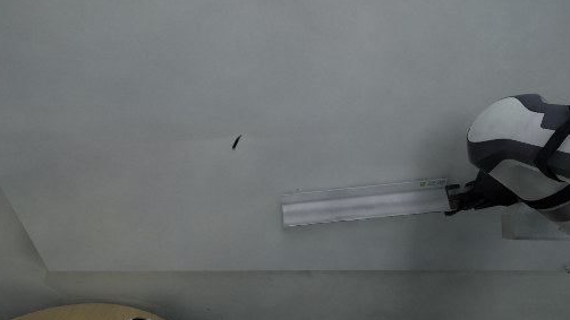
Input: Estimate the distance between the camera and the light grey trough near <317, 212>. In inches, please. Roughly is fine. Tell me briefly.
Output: 27 inches from the camera.
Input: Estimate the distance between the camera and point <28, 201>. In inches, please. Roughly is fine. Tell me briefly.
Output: 26 inches from the camera.
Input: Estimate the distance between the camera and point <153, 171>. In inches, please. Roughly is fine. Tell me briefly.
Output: 25 inches from the camera.
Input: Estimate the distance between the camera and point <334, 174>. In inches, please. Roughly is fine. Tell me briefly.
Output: 26 inches from the camera.
